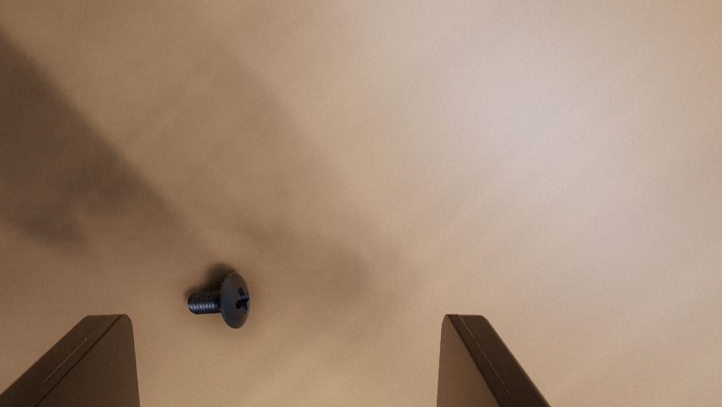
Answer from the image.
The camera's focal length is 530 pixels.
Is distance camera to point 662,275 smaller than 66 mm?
no
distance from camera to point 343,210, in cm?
14.6
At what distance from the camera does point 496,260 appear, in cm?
15.2
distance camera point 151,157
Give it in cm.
14.0
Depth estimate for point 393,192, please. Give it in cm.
14.6
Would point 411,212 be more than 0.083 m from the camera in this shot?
yes
